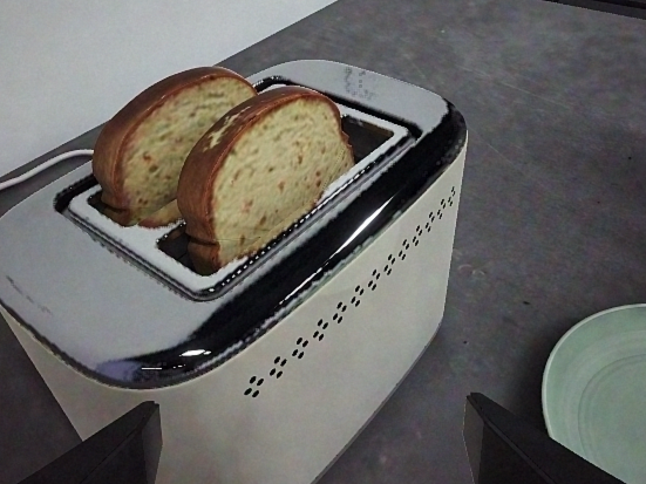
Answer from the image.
**The surface at [92, 87] or the surface at [2, 279]: which one is farther away from the camera?**
surface at [92, 87]

**Which of the surface at [31, 190] and the surface at [440, 292] is at the front, depth-wise?**
surface at [440, 292]

**Estimate the camera's range to the surface at [221, 468]. Give it in cm.**
26

**How far is the surface at [92, 87] located from the surface at [221, 468]? Give it in cm.**
54

**Estimate depth: the surface at [194, 59]. Give it in cm.**
77

**how far away is the surface at [160, 52] from the camera in this shot
Give it in cm.**
73

